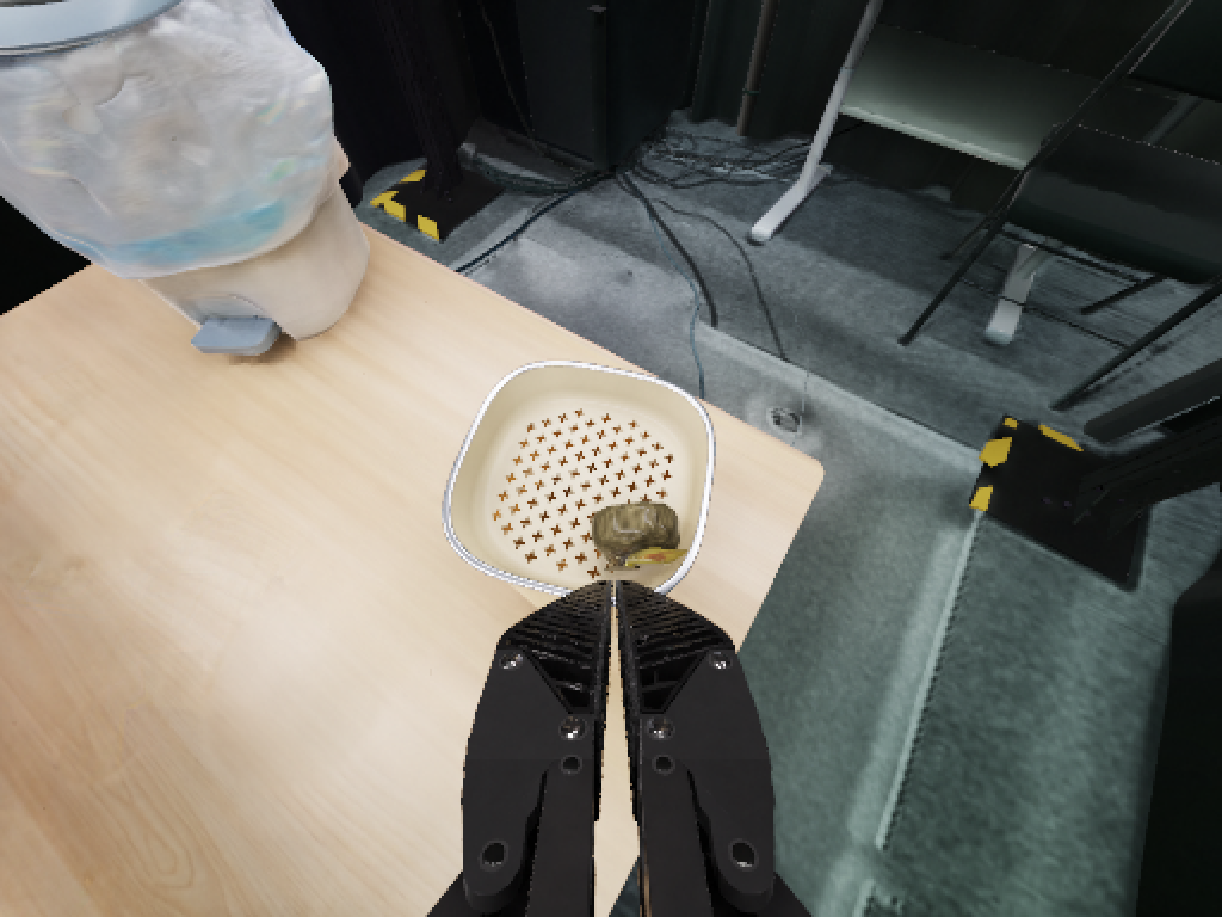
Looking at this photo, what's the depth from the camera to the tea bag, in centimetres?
21.9
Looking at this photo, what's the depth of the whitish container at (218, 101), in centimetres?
29.8
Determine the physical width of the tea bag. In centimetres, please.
4.4
